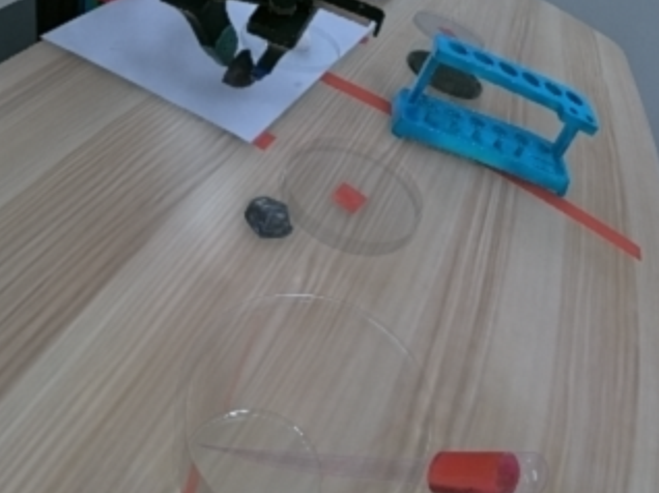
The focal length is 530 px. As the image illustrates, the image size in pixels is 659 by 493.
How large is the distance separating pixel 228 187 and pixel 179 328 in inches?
4.16

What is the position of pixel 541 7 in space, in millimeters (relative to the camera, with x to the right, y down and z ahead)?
(399, -422, 844)

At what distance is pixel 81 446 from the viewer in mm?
198

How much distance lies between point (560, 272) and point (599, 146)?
0.809ft

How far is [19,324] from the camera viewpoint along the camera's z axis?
221 mm

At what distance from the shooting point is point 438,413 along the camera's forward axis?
0.874ft

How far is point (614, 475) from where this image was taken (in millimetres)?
272

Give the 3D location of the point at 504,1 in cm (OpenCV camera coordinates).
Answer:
(30.2, -39.8, 78.3)

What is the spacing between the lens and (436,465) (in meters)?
0.123

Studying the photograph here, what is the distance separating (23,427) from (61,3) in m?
0.453

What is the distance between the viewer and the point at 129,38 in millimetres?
392

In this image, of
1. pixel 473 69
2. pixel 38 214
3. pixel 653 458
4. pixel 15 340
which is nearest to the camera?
pixel 15 340

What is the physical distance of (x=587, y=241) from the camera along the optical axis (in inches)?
16.08

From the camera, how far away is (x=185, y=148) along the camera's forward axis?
0.332 m

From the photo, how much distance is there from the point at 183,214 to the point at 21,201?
0.315ft

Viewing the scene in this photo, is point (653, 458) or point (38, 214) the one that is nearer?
point (38, 214)

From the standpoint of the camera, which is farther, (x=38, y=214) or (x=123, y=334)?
(x=38, y=214)
